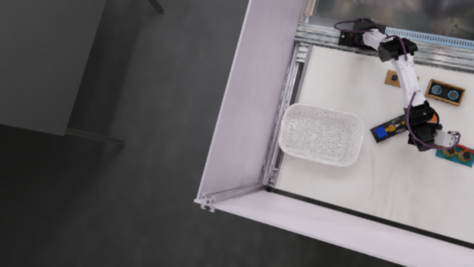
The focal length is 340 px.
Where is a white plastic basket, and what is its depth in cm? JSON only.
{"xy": [290, 118], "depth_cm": 161.5}
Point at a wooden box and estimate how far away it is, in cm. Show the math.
Pixel: (442, 84)
Edge pixels: (442, 101), (447, 83)
Size in pixels = √((447 - 442)² + (101 - 83)²) = 19 px
True size ≈ 8.1 cm
Distance from the camera = focal length × true size / size in pixels = 340 × 8.1 / 19 = 144.9 cm
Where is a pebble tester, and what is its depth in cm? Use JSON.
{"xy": [395, 128], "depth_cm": 151.4}
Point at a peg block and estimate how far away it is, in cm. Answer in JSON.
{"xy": [471, 161], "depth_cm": 144.9}
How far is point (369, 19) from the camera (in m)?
1.598
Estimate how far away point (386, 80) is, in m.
1.558
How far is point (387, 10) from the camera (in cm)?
159.9
